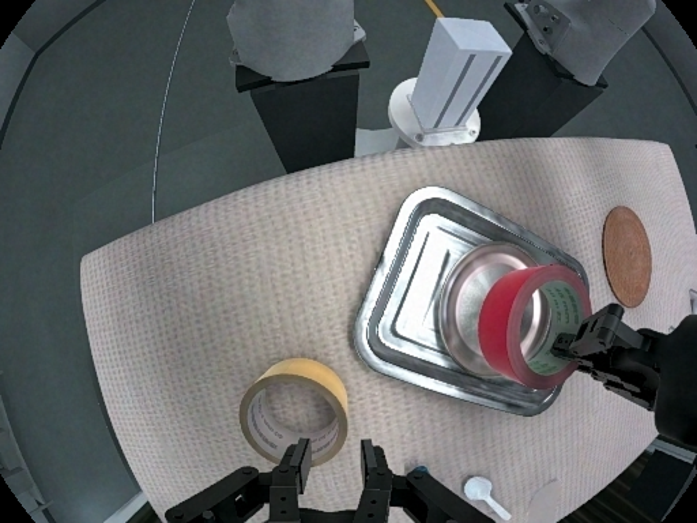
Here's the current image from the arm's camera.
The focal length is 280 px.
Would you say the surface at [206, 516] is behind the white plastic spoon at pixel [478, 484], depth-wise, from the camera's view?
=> no
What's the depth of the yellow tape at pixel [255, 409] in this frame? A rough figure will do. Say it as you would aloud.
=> twenty-two centimetres
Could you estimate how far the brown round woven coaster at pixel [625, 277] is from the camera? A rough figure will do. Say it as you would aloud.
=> twenty-seven centimetres
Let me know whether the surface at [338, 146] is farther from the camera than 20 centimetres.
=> yes
